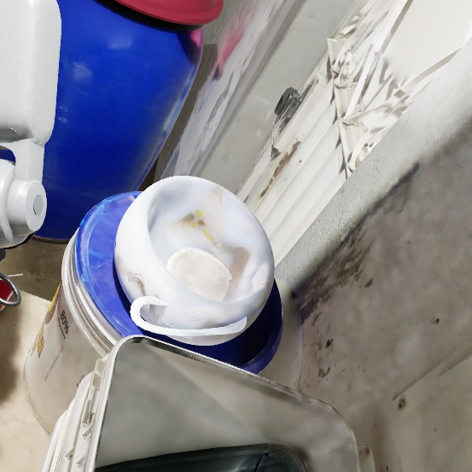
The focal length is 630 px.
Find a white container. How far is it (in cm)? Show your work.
Position in the image: (144, 271)
Edge pixels: (116, 235), (272, 287)
Apparent span = √((272 - 116)² + (287 - 235)²) = 164 px
True span ≈ 18.1 cm
Distance from the camera = focal length · true span / apparent span = 630 · 18.1 / 164 = 69.5 cm
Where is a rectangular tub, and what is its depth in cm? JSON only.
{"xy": [206, 399], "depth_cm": 58.6}
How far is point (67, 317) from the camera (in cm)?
74.3
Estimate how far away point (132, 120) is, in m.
1.915
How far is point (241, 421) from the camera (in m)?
0.604
